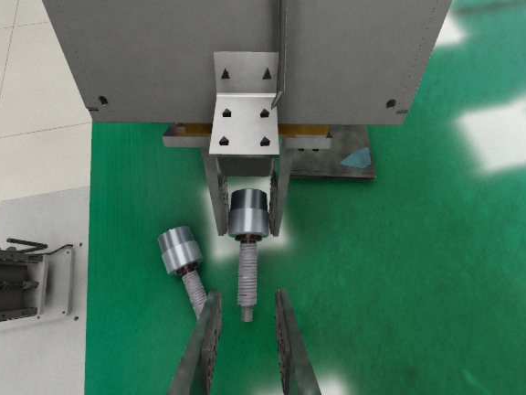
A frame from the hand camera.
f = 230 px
From the tips of the fingers, how far forward along the approach axis is the surface at (x=517, y=251)?
A) 8.6 centimeters
B) 4.1 centimeters
A
From the tips of the fingers, how far forward along the approach axis is the grey metal cylinder at (x=178, y=261)?
A) 5.3 centimeters
B) 2.7 centimeters
A
From the tips of the fingers, how far forward along the approach axis is the grey coil spring at (x=247, y=256)?
A) 3.0 centimeters
B) 5.1 centimeters
A
